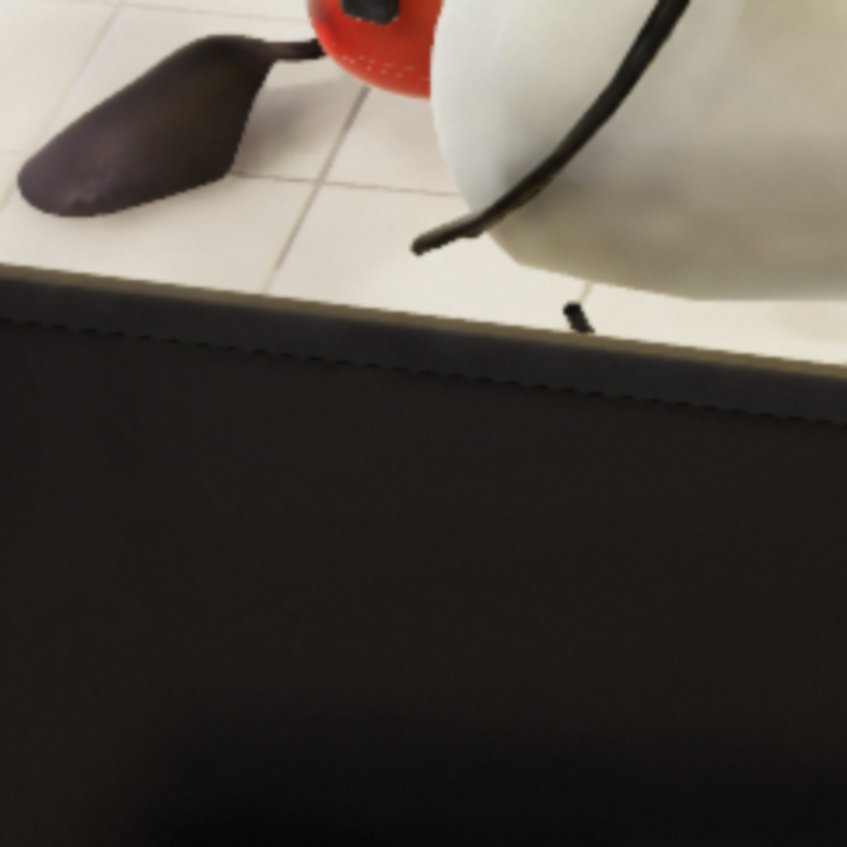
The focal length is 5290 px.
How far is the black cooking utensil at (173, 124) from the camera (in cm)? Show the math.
Real size ≈ 4.8 cm
Edge pixels: (140, 76), (213, 181)
Size in the image = sqrt((213 - 140)^2 + (181 - 76)^2) = 128 px
Depth = focal length * real size / size in the image = 5290 * 4.8 / 128 = 198.4 cm
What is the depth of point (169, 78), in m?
1.95
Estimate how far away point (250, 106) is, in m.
1.95
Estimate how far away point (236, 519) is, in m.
1.02
